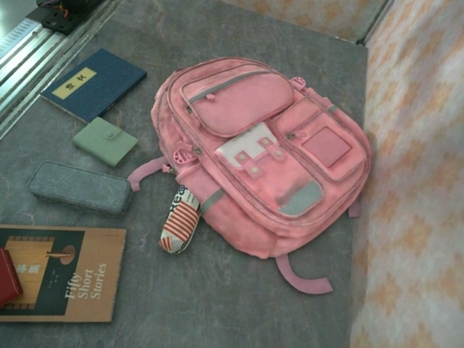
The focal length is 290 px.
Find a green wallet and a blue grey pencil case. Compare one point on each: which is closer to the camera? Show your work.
Green wallet: pixel (108, 144), depth ≈ 56.3 cm
Blue grey pencil case: pixel (96, 197), depth ≈ 48.7 cm
Compare the depths: 48.7 < 56.3
Closer: blue grey pencil case
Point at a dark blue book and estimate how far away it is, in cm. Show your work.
Pixel: (74, 93)
Edges: (63, 111), (129, 62)
Apparent size = √((129 − 63)² + (111 − 62)²) = 82 px
Actual size ≈ 18.6 cm
Depth = focal length × actual size ÷ apparent size = 290 × 18.6 ÷ 82 = 65.8 cm
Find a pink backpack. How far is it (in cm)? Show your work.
Pixel: (293, 170)
Edges: (154, 97), (356, 217)
Apparent size = √((356 − 154)² + (217 − 97)²) = 235 px
Actual size ≈ 46.9 cm
Depth = focal length × actual size ÷ apparent size = 290 × 46.9 ÷ 235 = 57.9 cm
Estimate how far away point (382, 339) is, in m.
0.400
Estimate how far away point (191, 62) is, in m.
0.728
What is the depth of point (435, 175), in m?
0.405
